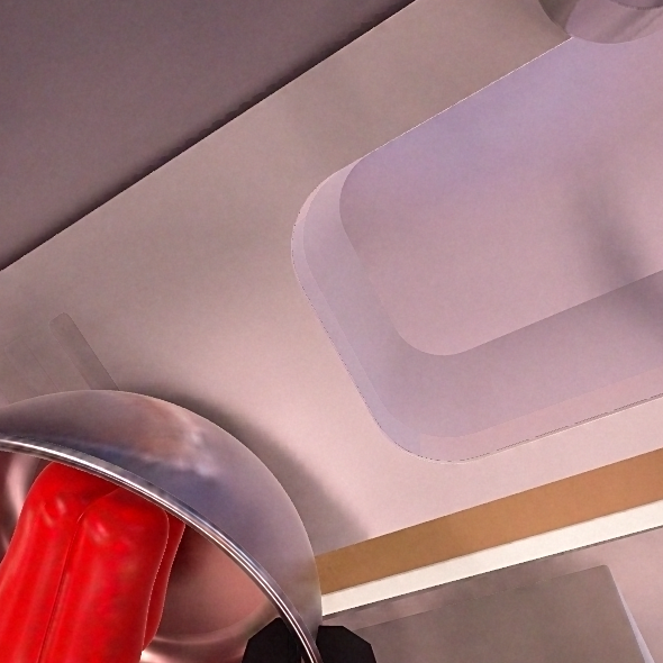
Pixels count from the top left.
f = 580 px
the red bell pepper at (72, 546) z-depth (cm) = 12.0
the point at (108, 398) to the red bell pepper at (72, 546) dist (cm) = 3.2
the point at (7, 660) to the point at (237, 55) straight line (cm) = 13.4
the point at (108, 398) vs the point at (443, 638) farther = point at (443, 638)
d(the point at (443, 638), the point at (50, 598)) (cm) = 51.8
